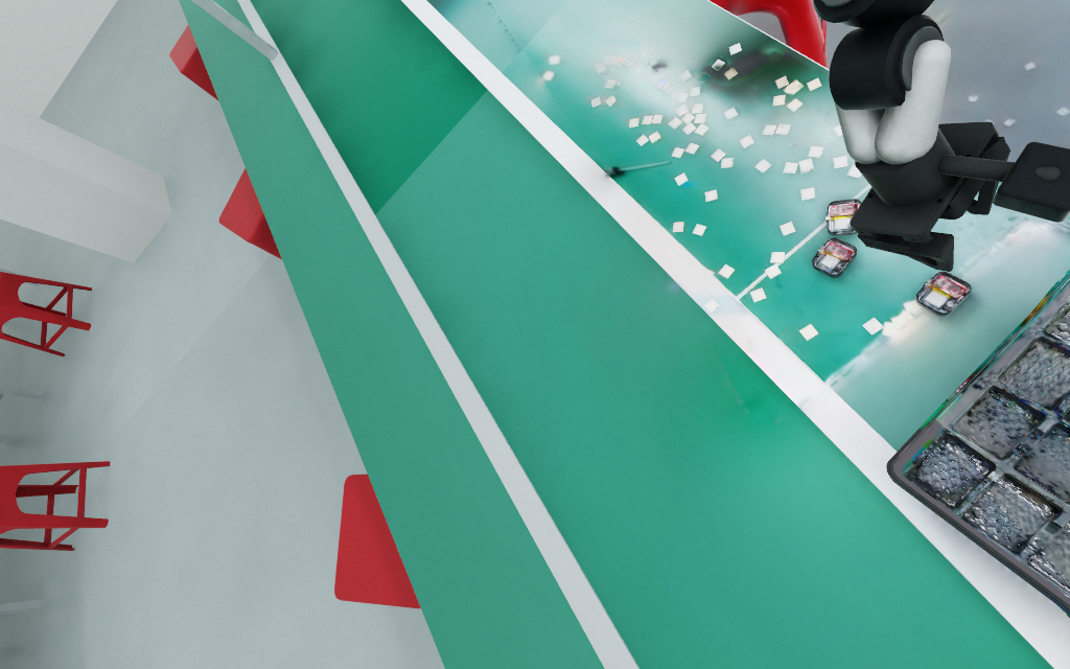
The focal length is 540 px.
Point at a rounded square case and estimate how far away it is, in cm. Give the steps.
Position in the image: (937, 294)
Edges: (926, 309), (958, 277)
Span in the image = sqrt((958 - 926)^2 + (309 - 277)^2) = 45 px
True span ≈ 4.7 cm
Distance from the camera = focal length * true span / span in the image = 540 * 4.7 / 45 = 56.4 cm
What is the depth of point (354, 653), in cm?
176.6
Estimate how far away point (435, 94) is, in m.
1.160
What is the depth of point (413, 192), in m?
1.112
